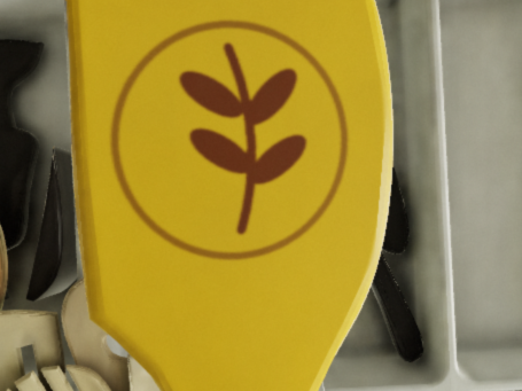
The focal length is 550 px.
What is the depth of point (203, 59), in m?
0.100
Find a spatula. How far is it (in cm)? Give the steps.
Pixel: (283, 154)
Endpoints: (81, 259), (384, 238)
Size in pixels = √((384 - 81)² + (259 - 238)²) = 304 px
Physical size ≈ 5.7 cm
Distance from the camera = focal length · physical size / size in pixels = 550 · 5.7 / 304 = 10.3 cm
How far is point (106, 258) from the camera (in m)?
0.099
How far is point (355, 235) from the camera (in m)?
0.106
